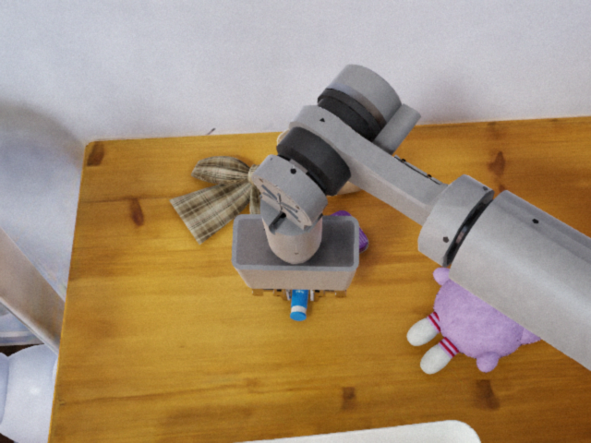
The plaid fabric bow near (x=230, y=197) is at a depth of 79.5cm.
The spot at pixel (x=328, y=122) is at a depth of 39.1cm.
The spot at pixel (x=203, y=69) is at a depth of 76.4cm.
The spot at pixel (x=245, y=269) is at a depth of 52.7cm.
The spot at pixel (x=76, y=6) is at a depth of 68.0cm.
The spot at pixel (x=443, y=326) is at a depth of 68.6cm.
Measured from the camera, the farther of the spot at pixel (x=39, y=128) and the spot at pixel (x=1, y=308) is the spot at pixel (x=1, y=308).
